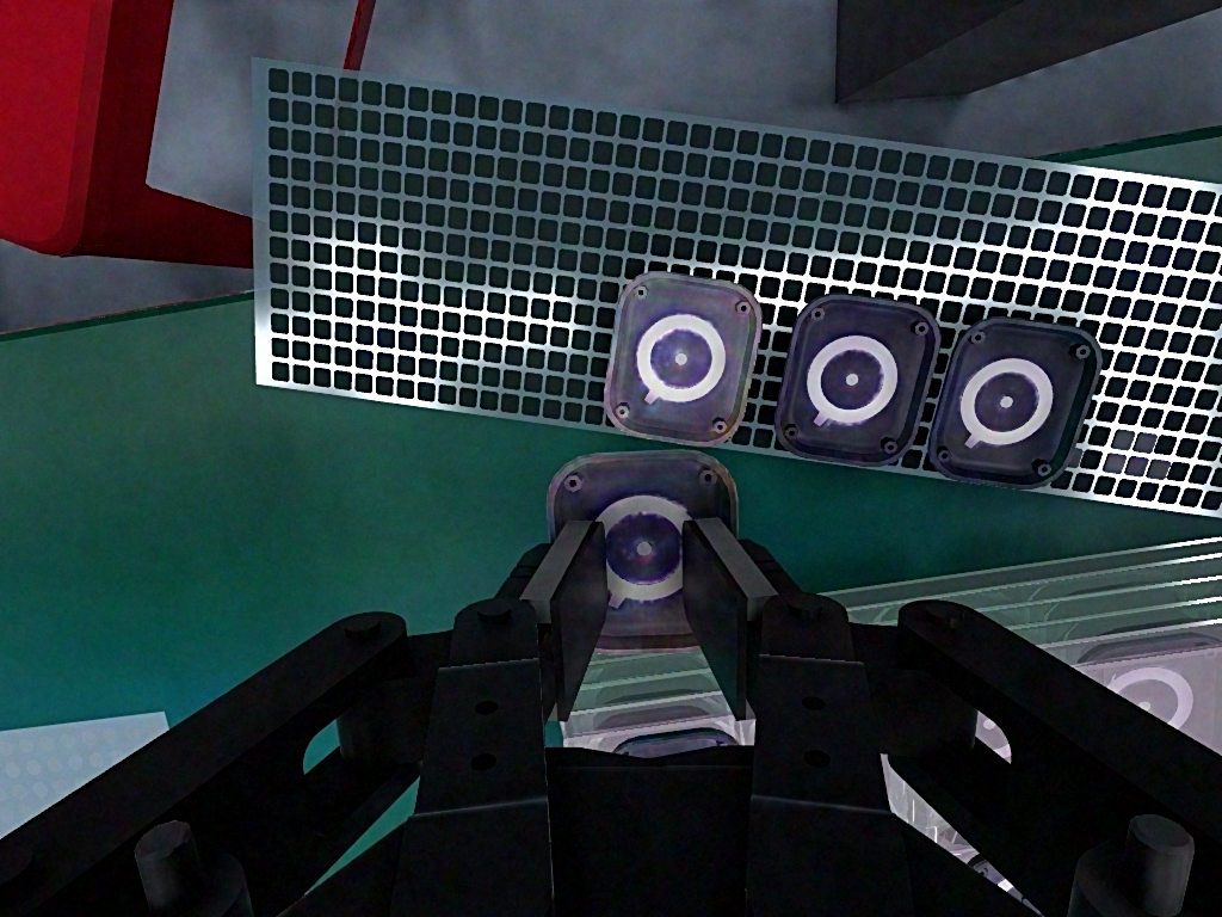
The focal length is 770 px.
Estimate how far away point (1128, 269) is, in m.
0.19
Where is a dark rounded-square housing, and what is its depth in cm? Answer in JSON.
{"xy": [1043, 382], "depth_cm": 20.0}
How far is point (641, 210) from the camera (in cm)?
19.5
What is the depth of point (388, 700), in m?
0.11
